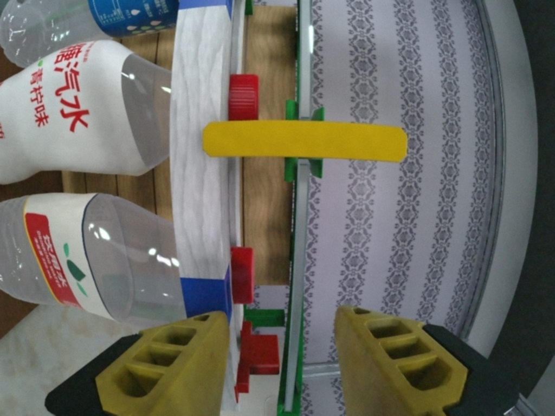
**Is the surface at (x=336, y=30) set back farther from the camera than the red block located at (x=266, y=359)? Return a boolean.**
true

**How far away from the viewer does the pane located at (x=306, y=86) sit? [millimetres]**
roughly 73 millimetres

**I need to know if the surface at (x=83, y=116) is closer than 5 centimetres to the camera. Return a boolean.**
false

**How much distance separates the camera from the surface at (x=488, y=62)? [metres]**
roughly 0.502 metres

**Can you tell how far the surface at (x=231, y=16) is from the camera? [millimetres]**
roughly 83 millimetres

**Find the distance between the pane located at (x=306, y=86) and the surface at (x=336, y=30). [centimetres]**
roughly 58.9 centimetres

